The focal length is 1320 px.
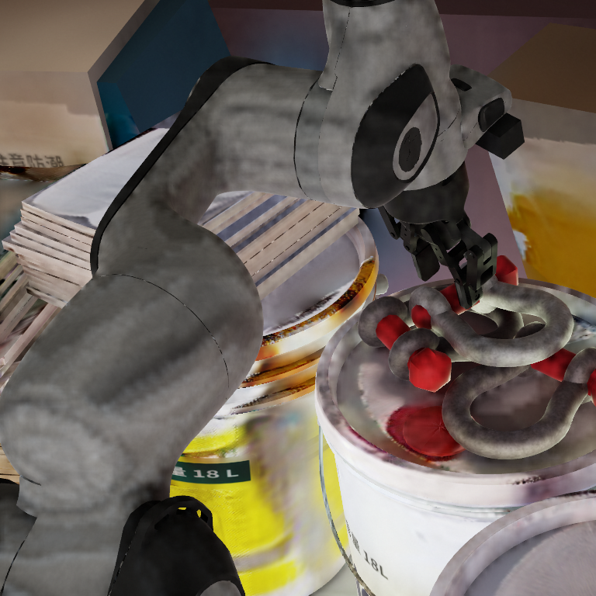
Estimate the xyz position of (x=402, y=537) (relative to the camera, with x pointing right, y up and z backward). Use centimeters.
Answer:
(8.9, -20.5, -112.9)

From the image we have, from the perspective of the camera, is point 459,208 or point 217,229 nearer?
point 459,208

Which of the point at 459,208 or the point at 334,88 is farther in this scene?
the point at 459,208

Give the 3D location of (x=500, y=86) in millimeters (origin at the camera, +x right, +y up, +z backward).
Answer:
(165, 172, -1074)

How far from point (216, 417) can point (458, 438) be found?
28.5cm

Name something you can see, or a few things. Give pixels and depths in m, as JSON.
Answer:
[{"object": "shackle", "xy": [460, 334], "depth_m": 1.148}]

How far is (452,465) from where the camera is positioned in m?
1.092

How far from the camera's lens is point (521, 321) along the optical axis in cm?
122.2

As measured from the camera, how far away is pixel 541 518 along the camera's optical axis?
100.3 cm

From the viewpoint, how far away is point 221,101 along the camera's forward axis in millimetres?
959

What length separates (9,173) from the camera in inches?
58.88

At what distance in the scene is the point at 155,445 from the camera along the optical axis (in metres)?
0.725

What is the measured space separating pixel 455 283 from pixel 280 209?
0.220 meters

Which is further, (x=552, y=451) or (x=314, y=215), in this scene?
(x=314, y=215)

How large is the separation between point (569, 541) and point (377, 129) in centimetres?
34.7

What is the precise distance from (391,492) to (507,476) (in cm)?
10.0

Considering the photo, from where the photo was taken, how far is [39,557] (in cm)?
70.6

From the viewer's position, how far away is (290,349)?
1.253 metres
